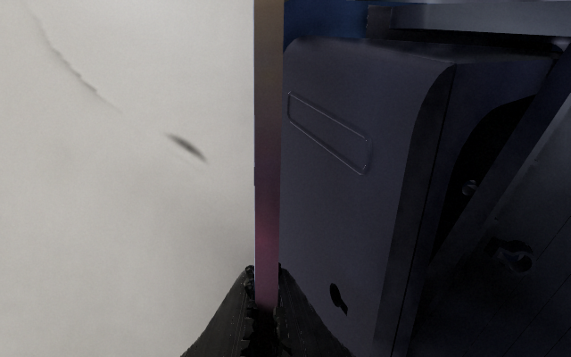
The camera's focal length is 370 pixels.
Could you estimate how far the spot at x=26, y=134 is from the camera? Give it in cm.

About 14.6 cm

For this image, determine the depth of the spot at x=46, y=168. Give it in cm.

About 15.1 cm

Give me the range from the camera to the spot at x=289, y=88. Give it in cm.

About 12.6 cm

What's the z-distance of the spot at x=550, y=44 from the camera? Give it in cm.

About 14.2 cm

Measure how far the spot at x=521, y=139 and the spot at x=26, y=134 are from each other. Give it in cm.

About 17.2 cm

What's the distance from my viewpoint to the spot at x=521, y=139? Give it in cm.

About 10.3 cm

